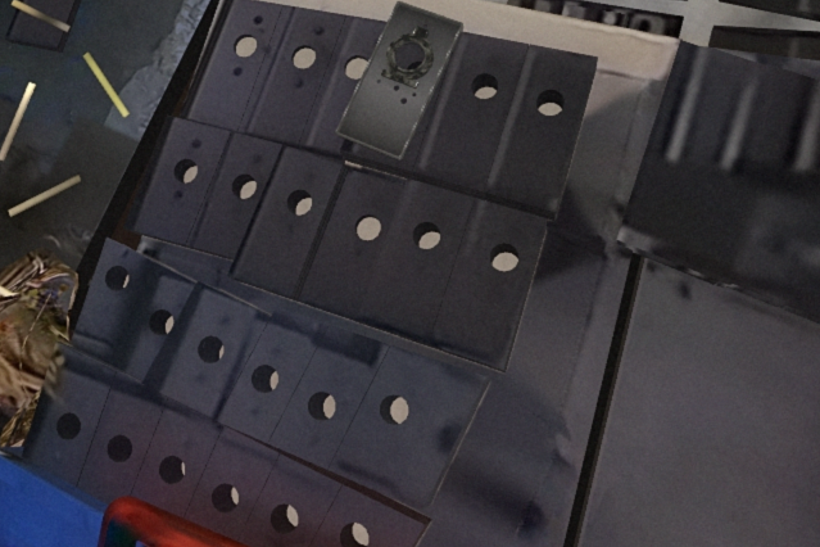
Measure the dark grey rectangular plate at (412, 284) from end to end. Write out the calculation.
Real span: about 10.4 cm
Opposite edges: (392, 332), (440, 187)
Span in pixels = sqrt((440 - 392)^2 + (332 - 187)^2) = 153 px
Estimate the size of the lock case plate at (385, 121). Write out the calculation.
Real span: about 10.9 cm
Opposite edges: (368, 147), (431, 11)
Span in pixels = sqrt((431 - 368)^2 + (147 - 11)^2) = 150 px
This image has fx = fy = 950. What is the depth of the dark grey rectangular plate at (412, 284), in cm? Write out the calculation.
Depth = focal length * real span / span in pixels = 950 * 10.4 / 153 = 64.6 cm
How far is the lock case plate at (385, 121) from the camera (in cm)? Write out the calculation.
Depth = focal length * real span / span in pixels = 950 * 10.9 / 150 = 69.0 cm
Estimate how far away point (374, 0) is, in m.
0.735
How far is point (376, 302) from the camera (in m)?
0.645
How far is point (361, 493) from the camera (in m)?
0.613
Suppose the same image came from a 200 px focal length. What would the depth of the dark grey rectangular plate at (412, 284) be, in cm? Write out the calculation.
Depth = focal length * real span / span in pixels = 200 * 10.4 / 153 = 13.6 cm
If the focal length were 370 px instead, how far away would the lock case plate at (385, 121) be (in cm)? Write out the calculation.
Depth = focal length * real span / span in pixels = 370 * 10.9 / 150 = 26.9 cm
